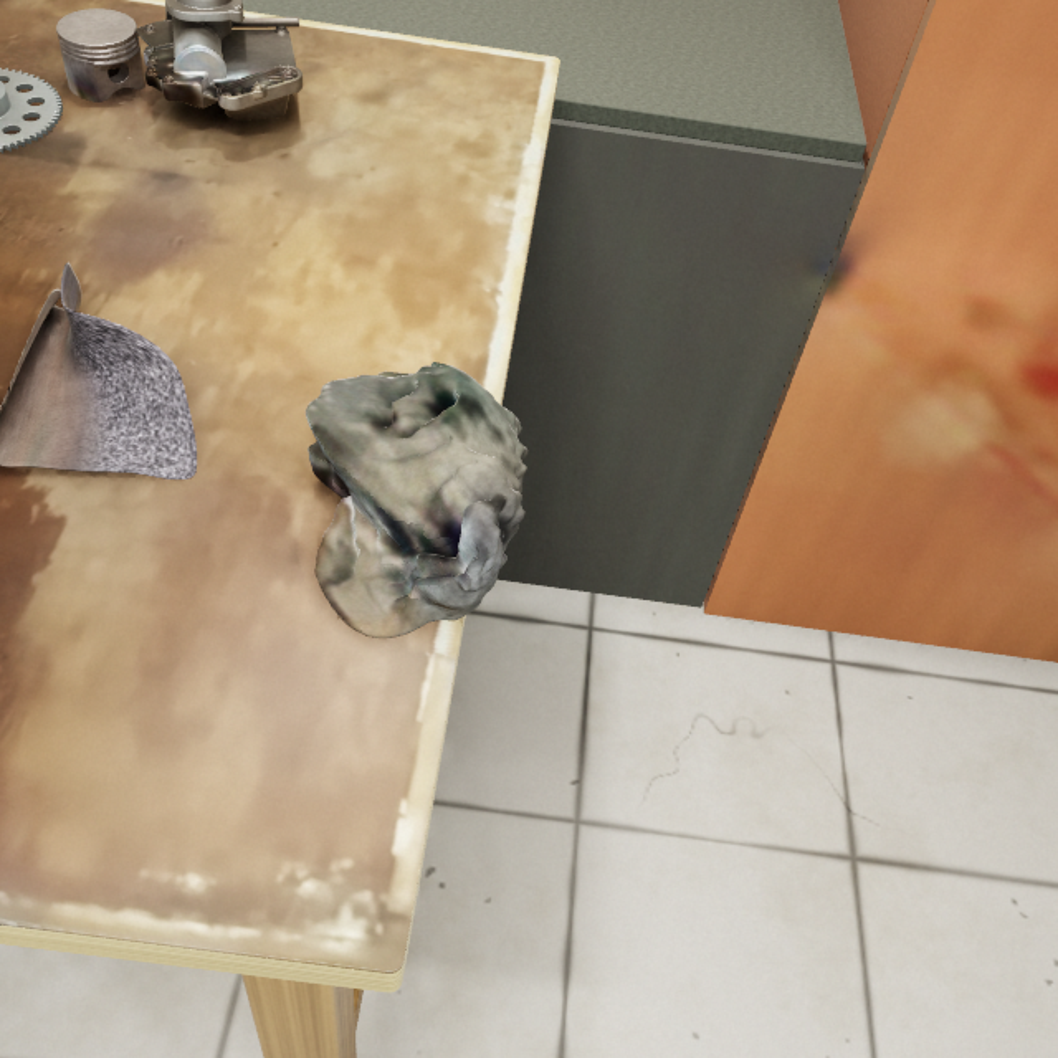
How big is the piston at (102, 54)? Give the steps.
Physical size ~ 5.9 cm
Edge pixels: (92, 8), (111, 95)
Size in pixels = sqrt((111 - 92)**2 + (95 - 8)**2) = 89 px
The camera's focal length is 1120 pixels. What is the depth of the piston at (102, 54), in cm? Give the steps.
Depth = focal length * physical size / size in pixels = 1120 * 5.9 / 89 = 74.2 cm
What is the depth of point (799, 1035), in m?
1.08
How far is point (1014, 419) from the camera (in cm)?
110.7
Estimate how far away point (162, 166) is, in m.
0.72
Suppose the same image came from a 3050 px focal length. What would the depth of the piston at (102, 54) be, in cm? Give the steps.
Depth = focal length * physical size / size in pixels = 3050 * 5.9 / 89 = 202.2 cm
